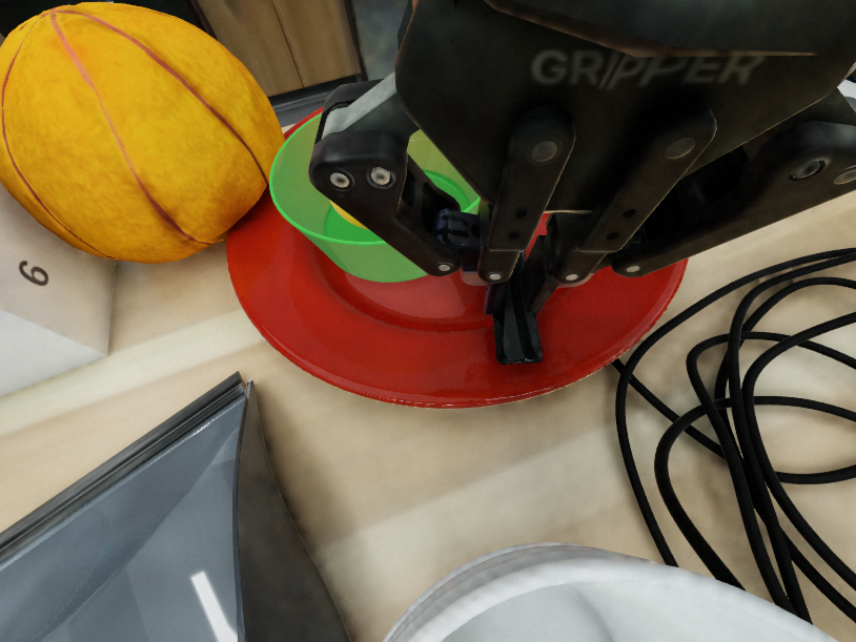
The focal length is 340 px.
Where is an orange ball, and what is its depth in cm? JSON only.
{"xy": [140, 109], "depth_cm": 14.6}
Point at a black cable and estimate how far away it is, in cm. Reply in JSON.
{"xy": [750, 443], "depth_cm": 12.7}
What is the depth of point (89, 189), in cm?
15.0
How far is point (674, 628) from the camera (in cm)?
6.2
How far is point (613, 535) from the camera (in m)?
0.13
